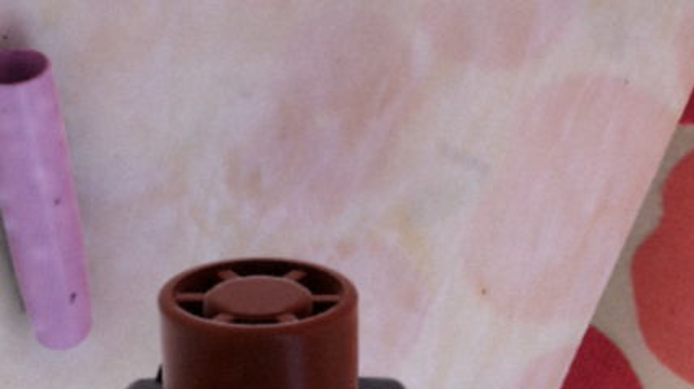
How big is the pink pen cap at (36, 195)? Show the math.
True span: about 5.8 cm
Edges: (7, 50), (67, 349)
Apparent span = sqrt((67 - 7)^2 + (349 - 50)^2) = 305 px
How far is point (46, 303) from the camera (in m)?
0.209
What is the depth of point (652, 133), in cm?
64.4
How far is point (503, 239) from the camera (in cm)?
47.1
